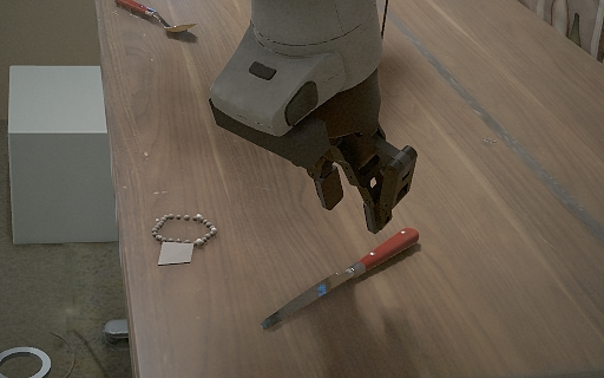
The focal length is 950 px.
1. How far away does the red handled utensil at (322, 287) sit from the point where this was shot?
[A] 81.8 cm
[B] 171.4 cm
[A]
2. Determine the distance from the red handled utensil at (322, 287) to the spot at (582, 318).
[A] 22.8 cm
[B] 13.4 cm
[A]
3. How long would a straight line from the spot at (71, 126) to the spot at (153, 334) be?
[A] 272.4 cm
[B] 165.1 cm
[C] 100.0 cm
[B]
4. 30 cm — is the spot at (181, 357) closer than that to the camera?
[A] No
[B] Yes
[A]
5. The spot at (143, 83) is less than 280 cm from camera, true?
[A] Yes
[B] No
[A]
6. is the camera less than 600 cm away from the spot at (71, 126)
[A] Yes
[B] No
[A]
